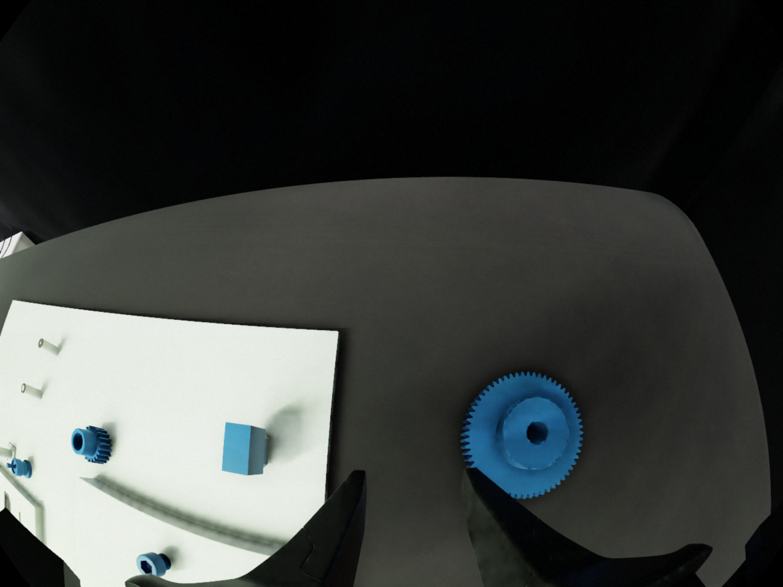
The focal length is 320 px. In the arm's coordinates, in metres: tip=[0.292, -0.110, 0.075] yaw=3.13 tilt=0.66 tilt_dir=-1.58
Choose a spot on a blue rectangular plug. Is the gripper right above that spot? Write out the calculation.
Blue rectangular plug: pixel (240, 456)
Going straight down, the gripper lands at: (408, 473)
Gap right in the picture: about -0.068 m
Gap up in the picture: about 0.004 m
Picture right, in the arm's axes = (cos(yaw), sin(yaw)) = (cos(3.13), sin(3.13)) = (-1.000, 0.012)
Picture up, in the arm's axes = (-sin(yaw), cos(yaw)) = (-0.012, -1.000)
Move = gap right * picture right + gap up * picture up = -0.068 * (-1.000, 0.012) + 0.004 * (-0.012, -1.000) = (0.068, -0.005) m
Goal = tip + move = (0.292, -0.110) + (0.068, -0.005) = (0.360, -0.115) m
Length of the move = sqrt(0.068^2 + (-0.005)^2) = 0.068 m
Lined up (within 0.02 m)? 0.068 >= 0.02, so no
